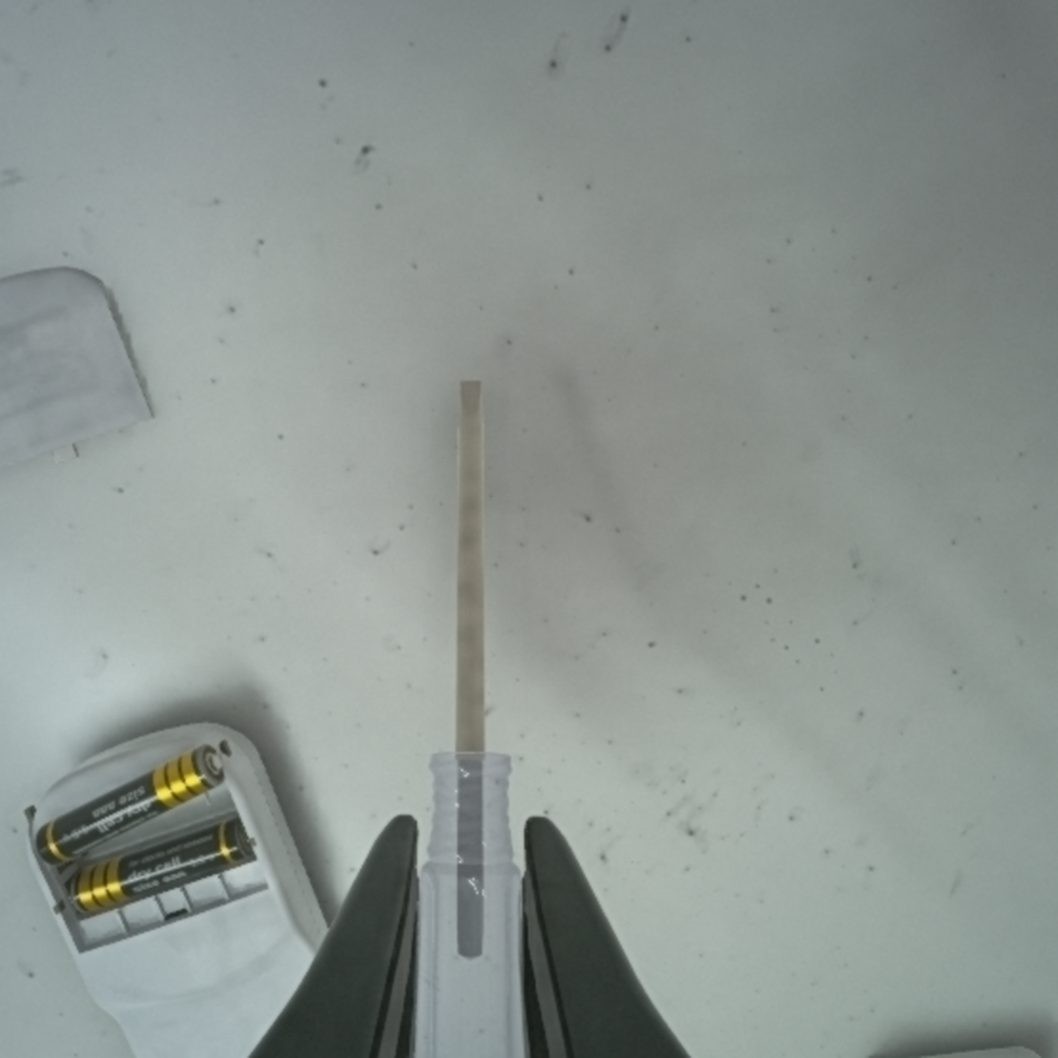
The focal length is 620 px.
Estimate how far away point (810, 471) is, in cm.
16.2
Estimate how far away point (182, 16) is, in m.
0.141
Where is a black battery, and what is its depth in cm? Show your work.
Pixel: (190, 859)
Edge pixels: (70, 895), (244, 835)
Apparent size = √((244 − 70)² + (895 − 835)²) = 184 px
Real size ≈ 4.3 cm
Distance from the camera = focal length × real size ÷ apparent size = 620 × 4.3 ÷ 184 = 14.5 cm
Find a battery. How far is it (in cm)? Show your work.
Pixel: (79, 831)
Edge pixels: (38, 851), (219, 760)
Apparent size = √((219 − 38)² + (851 − 760)²) = 203 px
Real size ≈ 4.4 cm
Distance from the camera = focal length × real size ÷ apparent size = 620 × 4.4 ÷ 203 = 13.4 cm
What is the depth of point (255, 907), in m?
0.147
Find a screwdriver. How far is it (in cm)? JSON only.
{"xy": [458, 949], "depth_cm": 8.4}
